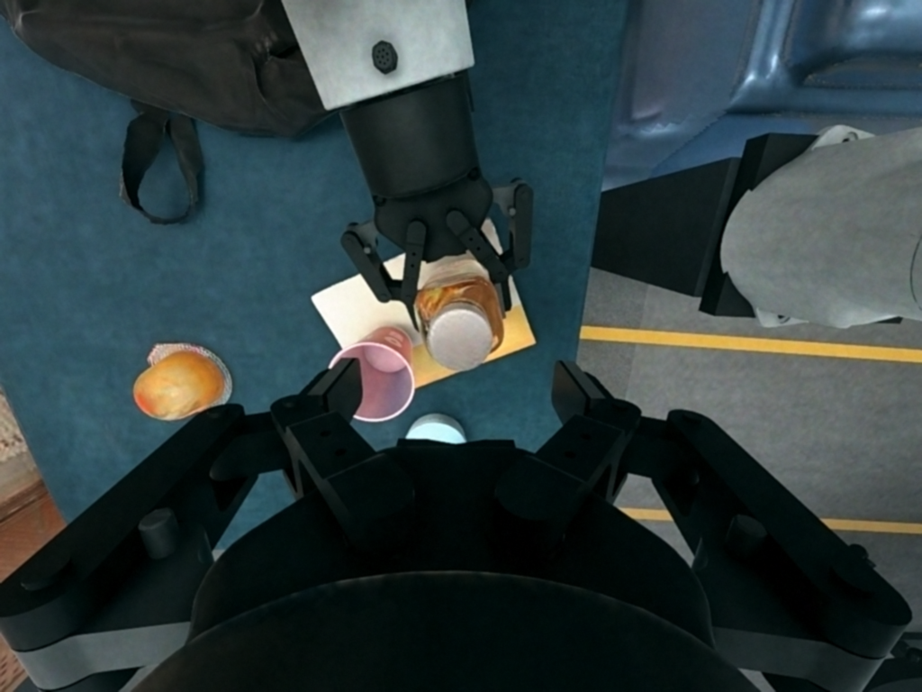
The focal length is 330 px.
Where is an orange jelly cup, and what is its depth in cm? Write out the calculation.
Pixel: (198, 376)
Edge pixels: (182, 343), (182, 417)
Apparent size = 417 - 343 = 74 px
Physical size ≈ 8.7 cm
Depth = focal length · physical size / apparent size = 330 · 8.7 / 74 = 38.8 cm
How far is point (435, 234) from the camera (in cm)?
23.5
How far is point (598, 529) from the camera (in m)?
0.062
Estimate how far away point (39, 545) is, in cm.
55.0
